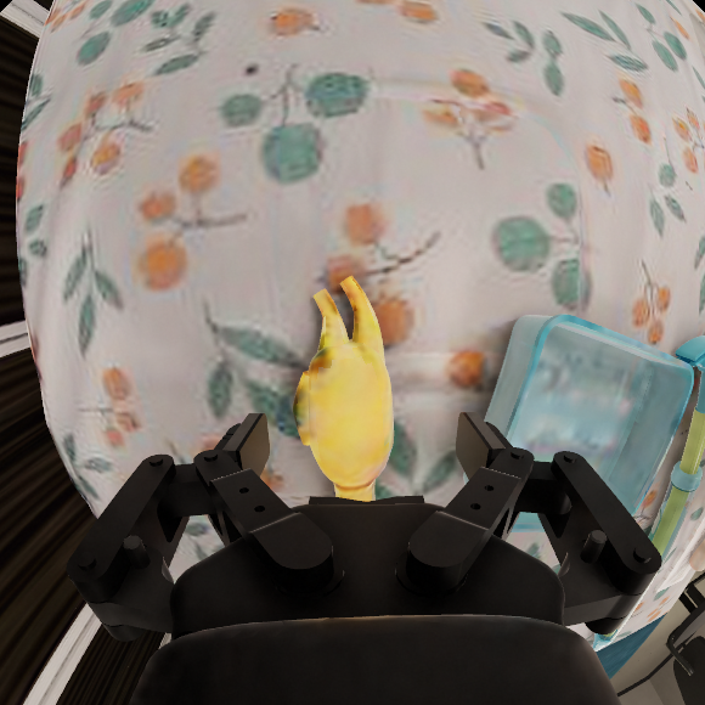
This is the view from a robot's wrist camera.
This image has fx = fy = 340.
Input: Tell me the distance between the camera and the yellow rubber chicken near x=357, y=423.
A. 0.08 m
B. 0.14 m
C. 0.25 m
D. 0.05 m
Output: B.
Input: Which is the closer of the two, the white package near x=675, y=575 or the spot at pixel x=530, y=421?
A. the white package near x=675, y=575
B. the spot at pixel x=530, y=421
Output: B.
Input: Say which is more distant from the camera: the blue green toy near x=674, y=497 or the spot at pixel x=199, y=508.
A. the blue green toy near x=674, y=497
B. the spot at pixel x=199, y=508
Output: A.
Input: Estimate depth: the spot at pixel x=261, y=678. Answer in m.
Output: 0.02 m
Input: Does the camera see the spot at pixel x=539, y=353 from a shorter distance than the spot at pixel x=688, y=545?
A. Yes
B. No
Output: A.
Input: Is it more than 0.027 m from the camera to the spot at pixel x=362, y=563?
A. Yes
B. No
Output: A.
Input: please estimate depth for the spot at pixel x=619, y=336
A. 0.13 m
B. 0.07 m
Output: A.
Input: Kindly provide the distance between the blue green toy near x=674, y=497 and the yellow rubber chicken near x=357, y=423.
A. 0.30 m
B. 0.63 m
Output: A.
